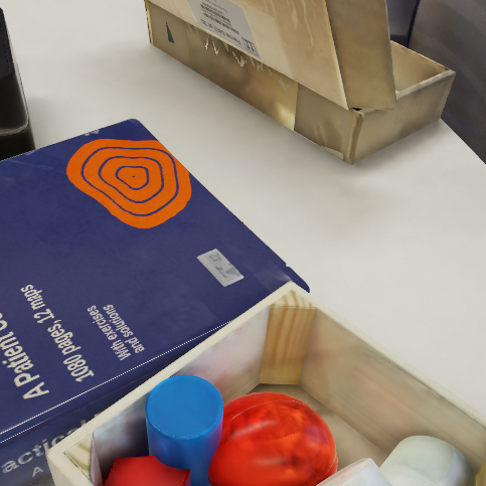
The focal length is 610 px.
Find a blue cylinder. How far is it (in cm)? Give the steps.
Pixel: (189, 406)
Edges: (148, 443), (219, 443)
Size in the image = 219 - 148 = 71 px
Actual size ≈ 2.7 cm
Depth = focal length * actual size / size in the image = 610 * 2.7 / 71 = 23.2 cm
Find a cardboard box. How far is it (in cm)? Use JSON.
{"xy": [284, 6], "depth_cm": 39.0}
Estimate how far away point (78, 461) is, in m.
0.214
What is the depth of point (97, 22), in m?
0.615
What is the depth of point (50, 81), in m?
0.526
